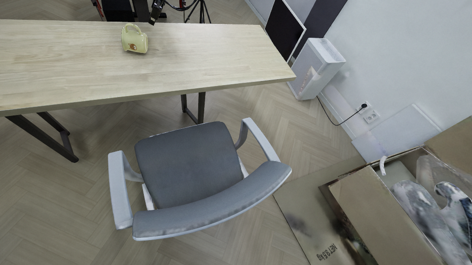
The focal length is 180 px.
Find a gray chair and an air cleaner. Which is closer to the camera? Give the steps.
Gray chair: pixel (202, 160), depth ~ 86.7 cm
Air cleaner: pixel (311, 68), depth ~ 167.6 cm
Comparison: 86.7 < 167.6
Closer: gray chair
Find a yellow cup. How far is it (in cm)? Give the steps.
Position in the image: (136, 37)
Edge pixels: (133, 51), (136, 25)
Size in pixels = sqrt((136 - 133)**2 + (51 - 25)**2) = 26 px
Physical size ~ 10.9 cm
Depth = focal length * physical size / size in pixels = 180 * 10.9 / 26 = 75.5 cm
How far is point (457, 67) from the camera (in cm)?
109.8
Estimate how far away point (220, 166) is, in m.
0.87
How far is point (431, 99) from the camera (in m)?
1.23
